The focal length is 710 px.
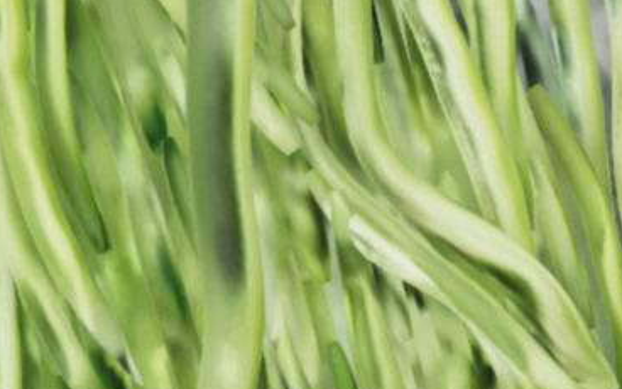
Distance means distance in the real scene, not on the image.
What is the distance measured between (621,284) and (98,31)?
0.144m

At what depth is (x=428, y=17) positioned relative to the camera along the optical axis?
168mm

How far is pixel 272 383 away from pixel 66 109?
0.082 metres

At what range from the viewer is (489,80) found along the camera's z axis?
17.3 centimetres

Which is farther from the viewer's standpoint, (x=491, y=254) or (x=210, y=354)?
(x=491, y=254)

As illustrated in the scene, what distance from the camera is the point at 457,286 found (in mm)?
158

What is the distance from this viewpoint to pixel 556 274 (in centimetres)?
18.0

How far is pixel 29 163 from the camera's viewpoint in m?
0.147

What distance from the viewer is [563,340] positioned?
162 mm

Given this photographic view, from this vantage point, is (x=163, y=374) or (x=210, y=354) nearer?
(x=210, y=354)

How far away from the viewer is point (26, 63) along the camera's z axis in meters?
0.154

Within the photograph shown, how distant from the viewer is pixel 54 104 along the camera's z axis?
153 mm

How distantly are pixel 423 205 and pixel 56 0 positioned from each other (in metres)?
0.094

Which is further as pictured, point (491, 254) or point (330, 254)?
point (330, 254)

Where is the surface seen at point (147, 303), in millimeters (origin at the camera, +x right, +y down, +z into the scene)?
(-38, 26, 162)

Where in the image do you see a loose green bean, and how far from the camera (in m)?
(222, 374), 0.099 m

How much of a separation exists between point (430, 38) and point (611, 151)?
0.222ft

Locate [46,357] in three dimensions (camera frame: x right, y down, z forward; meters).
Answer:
(-0.063, 0.039, 0.162)
